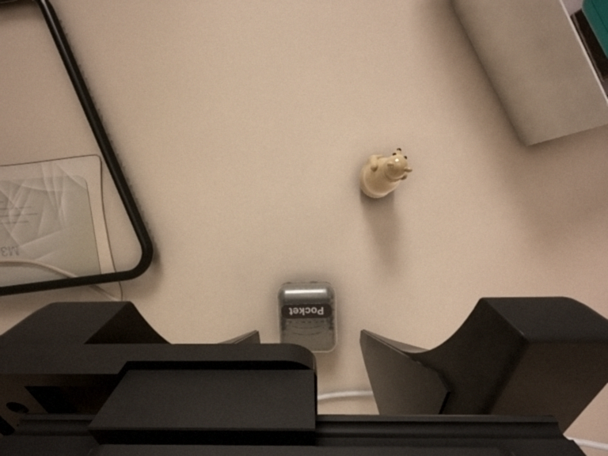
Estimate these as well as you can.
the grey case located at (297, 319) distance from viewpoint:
6 inches
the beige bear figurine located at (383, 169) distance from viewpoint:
5 inches
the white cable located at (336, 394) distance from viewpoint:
7 inches
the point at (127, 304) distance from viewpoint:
2 inches
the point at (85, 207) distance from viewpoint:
7 inches
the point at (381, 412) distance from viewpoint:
4 inches
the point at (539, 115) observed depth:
5 inches
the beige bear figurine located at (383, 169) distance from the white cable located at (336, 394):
7 inches
